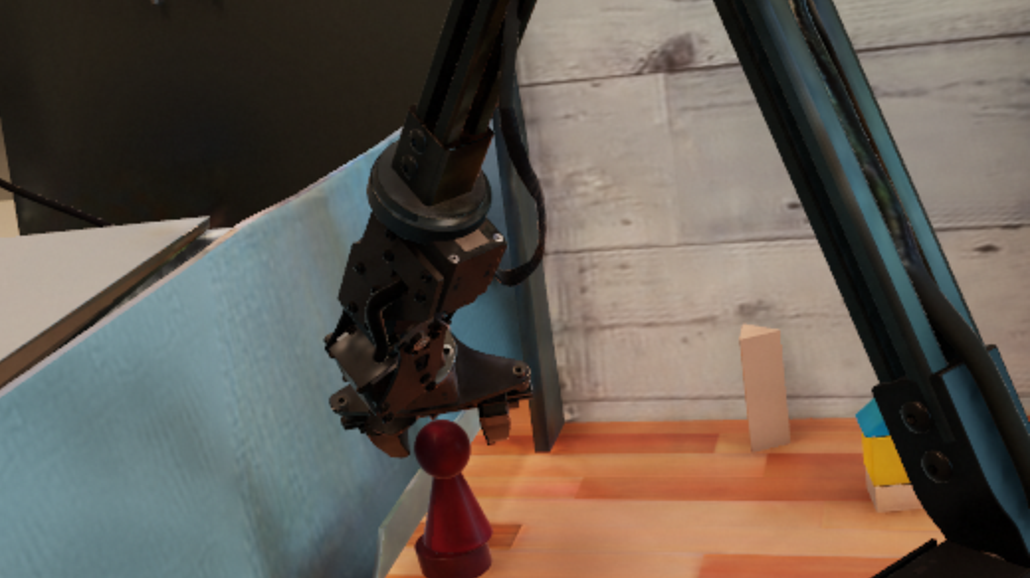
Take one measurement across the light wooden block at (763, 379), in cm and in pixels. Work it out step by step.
Actual size ≈ 7.6 cm
Edges: (758, 327), (771, 447)
Apparent size = sqrt((771 - 758)^2 + (447 - 327)^2) = 121 px
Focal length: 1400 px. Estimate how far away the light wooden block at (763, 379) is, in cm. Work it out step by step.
Distance = focal length * actual size / apparent size = 1400 * 7.6 / 121 = 87.9 cm
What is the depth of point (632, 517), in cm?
80.3
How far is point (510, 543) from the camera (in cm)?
79.8
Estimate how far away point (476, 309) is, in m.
1.17
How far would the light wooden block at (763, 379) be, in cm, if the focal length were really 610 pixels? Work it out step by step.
Distance = focal length * actual size / apparent size = 610 * 7.6 / 121 = 38.3 cm
